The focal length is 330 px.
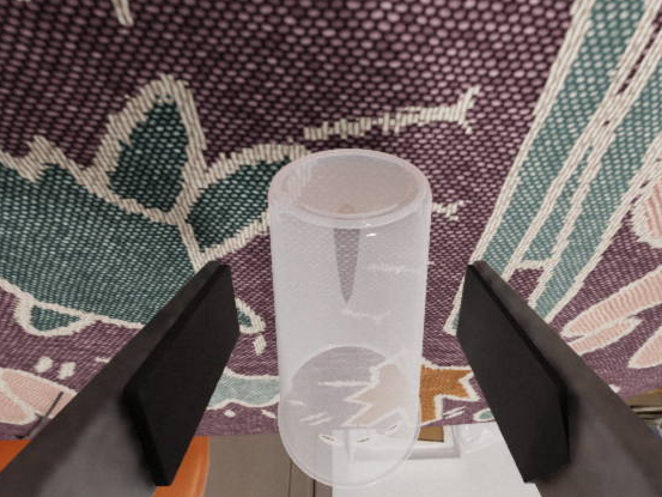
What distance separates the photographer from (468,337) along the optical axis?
104mm

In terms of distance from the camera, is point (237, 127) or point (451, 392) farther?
point (451, 392)

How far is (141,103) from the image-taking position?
0.354 ft

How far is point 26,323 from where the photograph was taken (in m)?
0.198

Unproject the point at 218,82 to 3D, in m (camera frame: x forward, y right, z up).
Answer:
(0.103, -0.034, 0.051)

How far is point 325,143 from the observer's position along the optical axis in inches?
4.65

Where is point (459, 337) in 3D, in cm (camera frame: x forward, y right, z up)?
(11.3, 4.4, -3.0)

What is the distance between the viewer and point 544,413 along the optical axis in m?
0.064

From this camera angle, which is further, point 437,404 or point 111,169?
point 437,404

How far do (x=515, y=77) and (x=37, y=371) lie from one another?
0.324 m

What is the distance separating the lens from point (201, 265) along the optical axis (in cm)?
16.2

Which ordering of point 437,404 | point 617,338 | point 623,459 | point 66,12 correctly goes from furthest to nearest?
point 437,404
point 617,338
point 66,12
point 623,459

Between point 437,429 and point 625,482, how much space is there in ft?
4.937

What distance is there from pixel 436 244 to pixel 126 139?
12.9 centimetres

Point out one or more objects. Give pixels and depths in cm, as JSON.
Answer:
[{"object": "frosted clear cup", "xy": [328, 414], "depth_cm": 13.0}]

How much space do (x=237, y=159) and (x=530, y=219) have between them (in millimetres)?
124

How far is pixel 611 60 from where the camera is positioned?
95 mm

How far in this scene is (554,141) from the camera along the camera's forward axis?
115 millimetres
